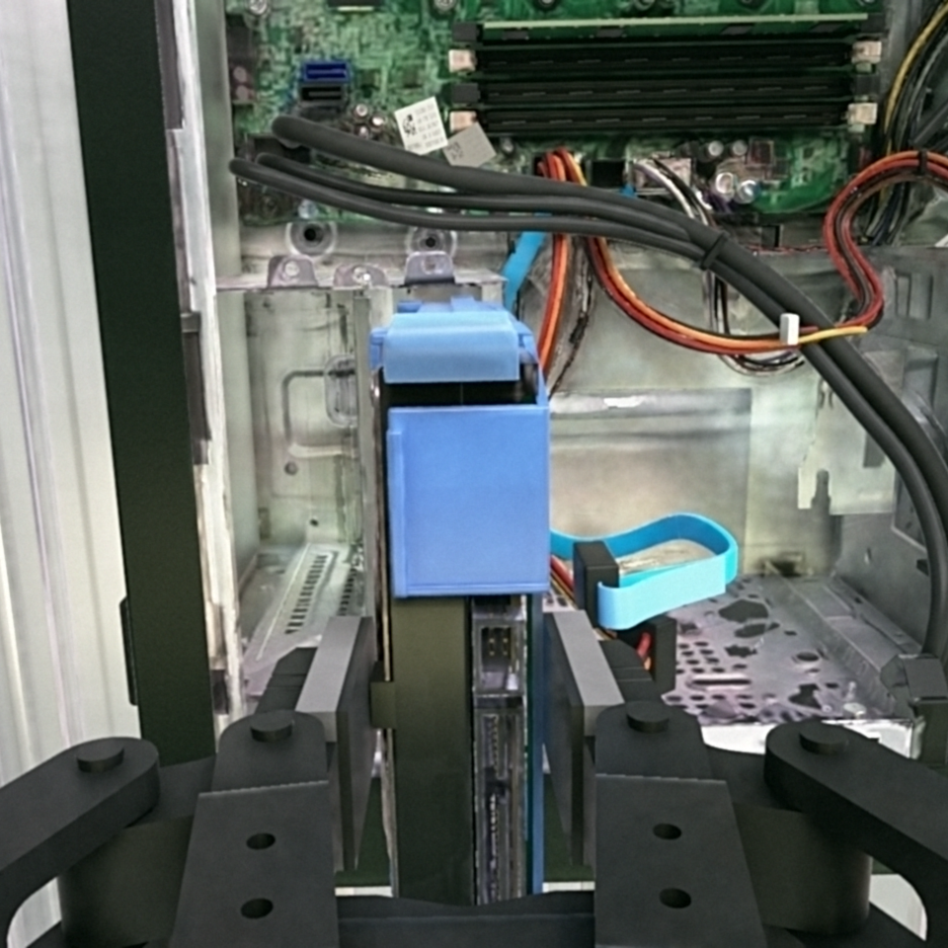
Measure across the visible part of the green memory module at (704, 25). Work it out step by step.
True size ≈ 13.4 cm
Endpoints: (483, 31), (859, 22)
Size in pixels = √((859 - 483)² + (31 - 22)²) = 376 px
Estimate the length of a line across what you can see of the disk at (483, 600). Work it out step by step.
True size ≈ 2.6 cm
Endpoints: (374, 601), (543, 600)
Size in pixels = √((543 - 374)² + (601 - 600)²) = 169 px
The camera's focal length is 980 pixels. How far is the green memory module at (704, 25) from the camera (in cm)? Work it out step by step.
Distance = focal length × true size / size in pixels = 980 × 13.4 / 376 = 34.9 cm
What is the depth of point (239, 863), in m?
0.080
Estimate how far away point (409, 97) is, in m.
0.372
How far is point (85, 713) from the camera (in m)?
0.452
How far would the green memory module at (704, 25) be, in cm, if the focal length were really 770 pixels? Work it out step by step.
Distance = focal length × true size / size in pixels = 770 × 13.4 / 376 = 27.4 cm
